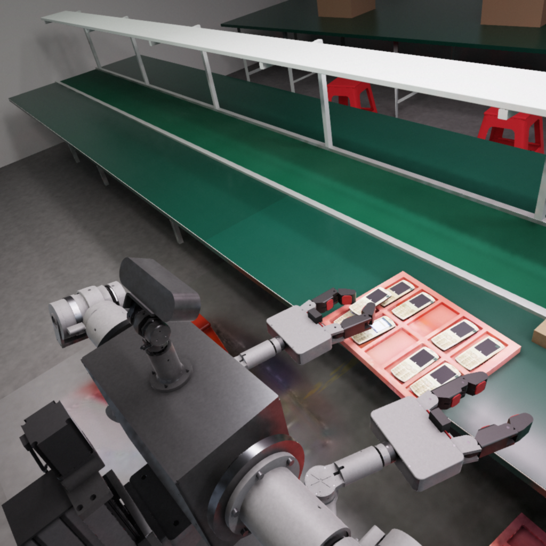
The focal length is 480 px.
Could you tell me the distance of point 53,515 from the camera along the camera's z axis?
66.8cm

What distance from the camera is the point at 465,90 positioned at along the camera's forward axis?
136.5 centimetres

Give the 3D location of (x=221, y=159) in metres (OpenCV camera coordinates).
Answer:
(-0.276, -0.602, 2.562)

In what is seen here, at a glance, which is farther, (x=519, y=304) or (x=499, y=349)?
(x=519, y=304)

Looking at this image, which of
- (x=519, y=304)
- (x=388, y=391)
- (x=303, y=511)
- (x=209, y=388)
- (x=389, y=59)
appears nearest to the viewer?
(x=303, y=511)

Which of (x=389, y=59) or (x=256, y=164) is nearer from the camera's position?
(x=389, y=59)

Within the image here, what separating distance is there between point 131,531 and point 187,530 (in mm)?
110

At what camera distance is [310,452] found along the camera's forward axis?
2011 millimetres

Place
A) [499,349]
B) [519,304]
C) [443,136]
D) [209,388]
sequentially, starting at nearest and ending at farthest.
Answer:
[209,388] < [499,349] < [519,304] < [443,136]

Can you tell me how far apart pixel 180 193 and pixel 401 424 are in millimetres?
1689

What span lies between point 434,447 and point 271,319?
57.5 centimetres

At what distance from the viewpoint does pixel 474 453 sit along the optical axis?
3.162 ft

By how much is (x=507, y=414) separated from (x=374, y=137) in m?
1.680

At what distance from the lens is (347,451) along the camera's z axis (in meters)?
1.986

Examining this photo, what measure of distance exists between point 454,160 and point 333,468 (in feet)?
5.415

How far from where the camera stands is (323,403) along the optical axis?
2.191 metres

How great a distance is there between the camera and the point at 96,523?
0.678 m

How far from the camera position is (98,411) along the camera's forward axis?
2.371m

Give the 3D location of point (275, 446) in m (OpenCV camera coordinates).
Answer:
(0.004, 0.238, 0.664)

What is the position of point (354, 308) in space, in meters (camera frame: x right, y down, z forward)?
(0.242, 0.107, 1.436)

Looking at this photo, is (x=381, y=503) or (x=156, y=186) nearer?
(x=381, y=503)

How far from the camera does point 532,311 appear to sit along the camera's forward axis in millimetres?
1387

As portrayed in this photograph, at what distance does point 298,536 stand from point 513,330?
101.6 centimetres
